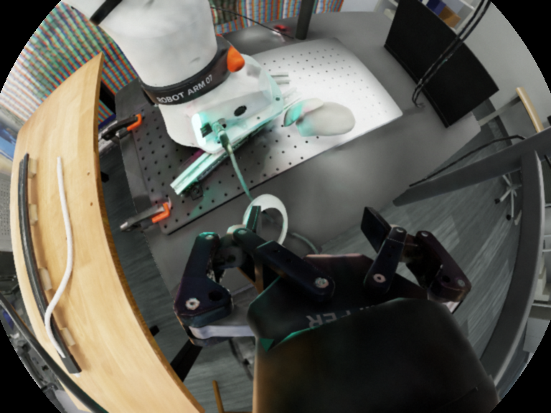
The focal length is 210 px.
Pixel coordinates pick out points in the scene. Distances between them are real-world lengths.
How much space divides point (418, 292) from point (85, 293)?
0.586 metres

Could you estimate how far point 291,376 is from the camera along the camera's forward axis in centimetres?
3.6

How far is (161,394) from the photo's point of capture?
27.6 cm

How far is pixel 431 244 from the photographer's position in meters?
0.099

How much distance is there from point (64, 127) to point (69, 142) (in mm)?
91

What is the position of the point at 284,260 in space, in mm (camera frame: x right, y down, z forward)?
(4, 24, 88)

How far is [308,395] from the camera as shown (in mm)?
29

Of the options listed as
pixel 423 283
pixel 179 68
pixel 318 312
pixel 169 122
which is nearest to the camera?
pixel 318 312

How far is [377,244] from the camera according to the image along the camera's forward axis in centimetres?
13.4

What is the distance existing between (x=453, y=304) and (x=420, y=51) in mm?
632

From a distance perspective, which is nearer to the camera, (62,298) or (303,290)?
(303,290)

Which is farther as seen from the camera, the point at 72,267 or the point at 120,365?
the point at 72,267

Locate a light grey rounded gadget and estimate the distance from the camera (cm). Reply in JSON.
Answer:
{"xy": [331, 117], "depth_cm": 29.9}

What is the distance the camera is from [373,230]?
0.141m

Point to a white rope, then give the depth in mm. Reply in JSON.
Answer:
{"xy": [66, 211], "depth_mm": 318}

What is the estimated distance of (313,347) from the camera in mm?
38

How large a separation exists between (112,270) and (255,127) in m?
0.408

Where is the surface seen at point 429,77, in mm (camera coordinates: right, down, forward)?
(303, -253, 266)

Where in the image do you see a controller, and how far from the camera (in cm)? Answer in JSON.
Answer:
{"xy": [261, 201], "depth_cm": 27.3}

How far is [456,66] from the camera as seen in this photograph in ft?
0.878
